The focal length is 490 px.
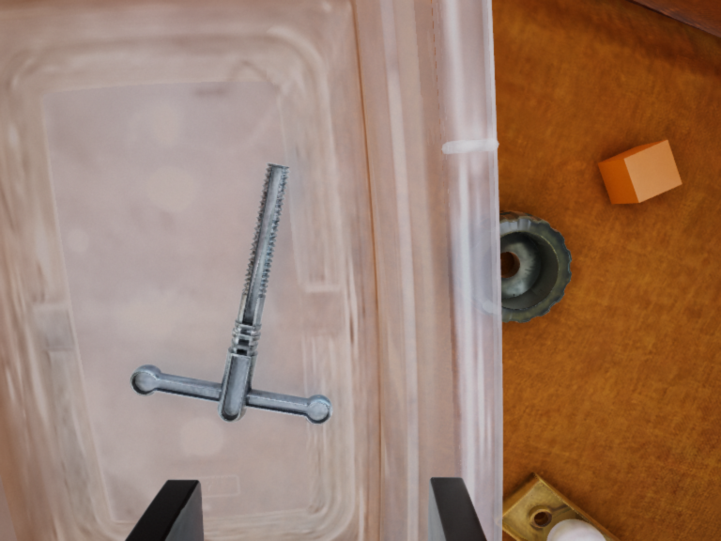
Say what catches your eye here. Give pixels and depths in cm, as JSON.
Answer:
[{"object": "orange cube", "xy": [651, 167], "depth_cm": 25.4}]

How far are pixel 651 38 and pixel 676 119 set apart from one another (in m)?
0.048

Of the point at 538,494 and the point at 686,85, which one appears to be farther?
the point at 538,494

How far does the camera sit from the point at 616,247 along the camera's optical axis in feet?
0.938

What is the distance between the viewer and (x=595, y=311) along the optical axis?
29.2 centimetres

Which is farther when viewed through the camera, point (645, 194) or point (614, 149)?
point (614, 149)

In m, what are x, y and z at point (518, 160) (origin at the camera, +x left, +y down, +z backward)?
(-0.090, -0.063, -0.276)

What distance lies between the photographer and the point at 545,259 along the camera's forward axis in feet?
0.879

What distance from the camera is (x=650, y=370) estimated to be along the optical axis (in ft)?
0.990

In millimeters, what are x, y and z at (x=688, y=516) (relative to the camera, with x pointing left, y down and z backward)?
(-218, 163, -322)

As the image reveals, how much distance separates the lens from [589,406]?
0.998 feet

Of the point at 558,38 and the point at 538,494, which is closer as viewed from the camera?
the point at 558,38

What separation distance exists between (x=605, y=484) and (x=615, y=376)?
75 mm

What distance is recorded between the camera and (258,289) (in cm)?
27.0

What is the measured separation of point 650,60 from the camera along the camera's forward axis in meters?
0.277

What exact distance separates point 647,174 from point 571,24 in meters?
0.095

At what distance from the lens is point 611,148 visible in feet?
0.912

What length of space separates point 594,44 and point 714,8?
0.194 feet
